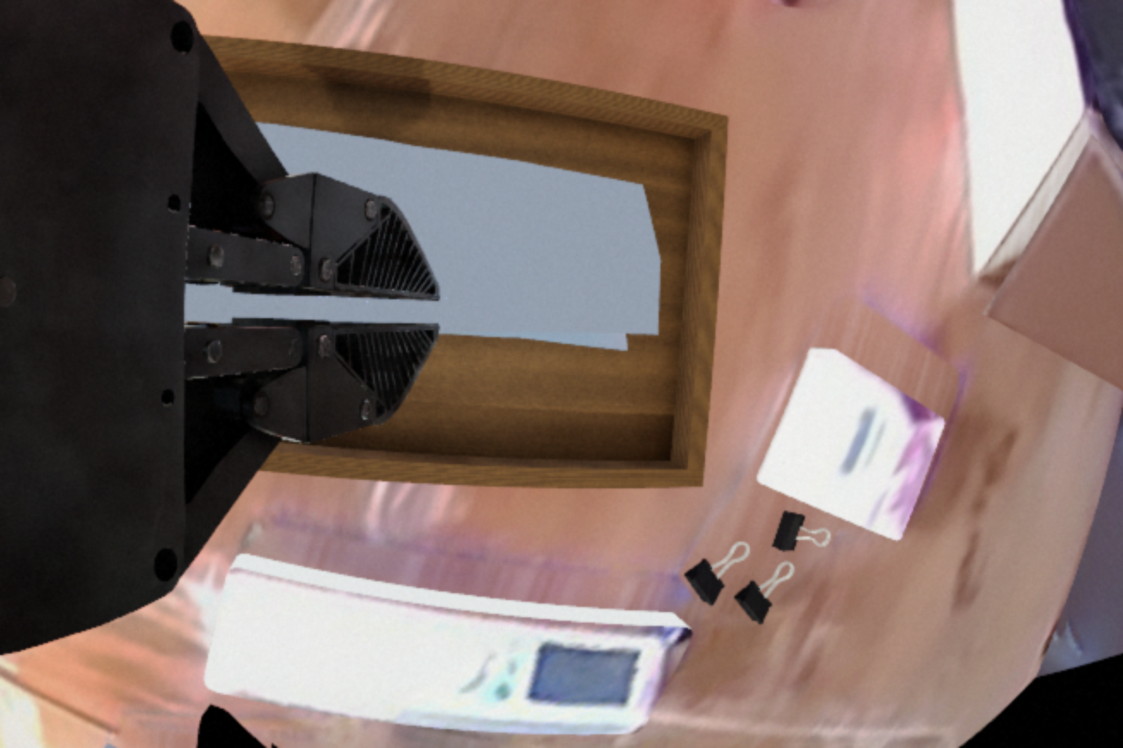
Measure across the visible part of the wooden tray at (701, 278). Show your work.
Real size: about 14.4 cm
Endpoints: (687, 469), (712, 130)
Apparent size = sqrt((712 - 687)^2 + (469 - 130)^2) = 340 px
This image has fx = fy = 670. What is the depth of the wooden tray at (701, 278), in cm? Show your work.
Distance from the camera = focal length * real size / apparent size = 670 * 14.4 / 340 = 28.4 cm
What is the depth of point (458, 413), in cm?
25.6
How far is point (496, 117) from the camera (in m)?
0.267
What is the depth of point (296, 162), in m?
0.199
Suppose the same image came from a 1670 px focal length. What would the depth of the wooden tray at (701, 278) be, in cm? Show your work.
Distance from the camera = focal length * real size / apparent size = 1670 * 14.4 / 340 = 70.7 cm
